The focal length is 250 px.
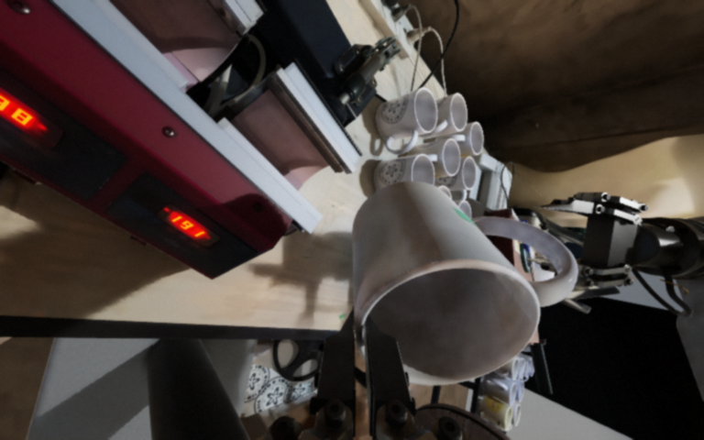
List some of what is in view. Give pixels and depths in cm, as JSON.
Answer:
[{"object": "printed white mug", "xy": [422, 115], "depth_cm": 53.0}]

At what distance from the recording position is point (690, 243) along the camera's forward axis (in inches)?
10.29

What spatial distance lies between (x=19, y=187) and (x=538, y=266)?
1.221m

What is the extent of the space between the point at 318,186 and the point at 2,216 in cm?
33.9

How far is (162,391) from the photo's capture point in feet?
1.616

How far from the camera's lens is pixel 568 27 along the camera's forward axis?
0.615 meters

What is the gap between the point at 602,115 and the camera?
729 millimetres

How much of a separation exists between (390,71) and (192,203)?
52.0cm

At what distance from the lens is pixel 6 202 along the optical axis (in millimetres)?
220

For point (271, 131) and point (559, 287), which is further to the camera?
point (271, 131)

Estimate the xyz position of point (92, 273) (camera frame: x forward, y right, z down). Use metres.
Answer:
(0.258, -0.272, 0.056)

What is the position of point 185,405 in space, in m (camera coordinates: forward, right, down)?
(0.442, -0.299, 0.334)

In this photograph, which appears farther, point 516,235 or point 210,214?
point 210,214

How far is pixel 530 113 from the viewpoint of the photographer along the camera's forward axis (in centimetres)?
87.8

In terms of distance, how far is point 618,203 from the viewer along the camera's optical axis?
243mm

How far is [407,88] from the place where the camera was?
23.36 inches

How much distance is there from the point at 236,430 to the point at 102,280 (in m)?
0.328

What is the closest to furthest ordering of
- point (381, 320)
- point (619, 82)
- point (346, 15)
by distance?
1. point (381, 320)
2. point (346, 15)
3. point (619, 82)
